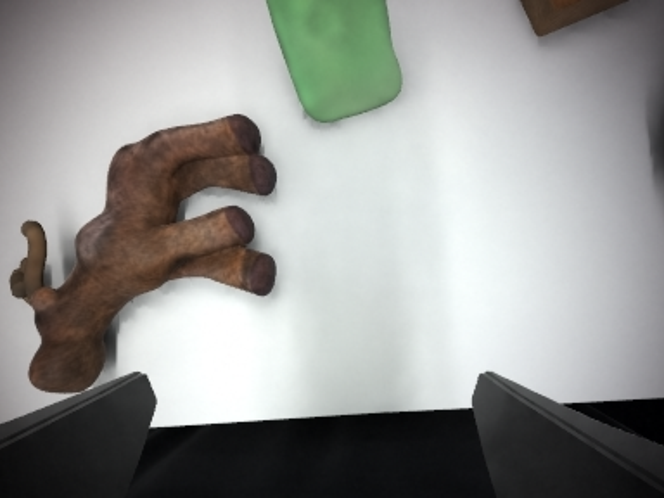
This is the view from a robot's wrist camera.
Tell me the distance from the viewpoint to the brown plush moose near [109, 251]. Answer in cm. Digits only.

33.1

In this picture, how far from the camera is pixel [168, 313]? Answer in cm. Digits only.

38.8

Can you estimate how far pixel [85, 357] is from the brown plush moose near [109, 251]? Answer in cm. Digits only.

7.6

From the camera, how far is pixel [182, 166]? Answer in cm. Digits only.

36.3

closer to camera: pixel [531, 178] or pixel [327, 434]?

pixel [531, 178]

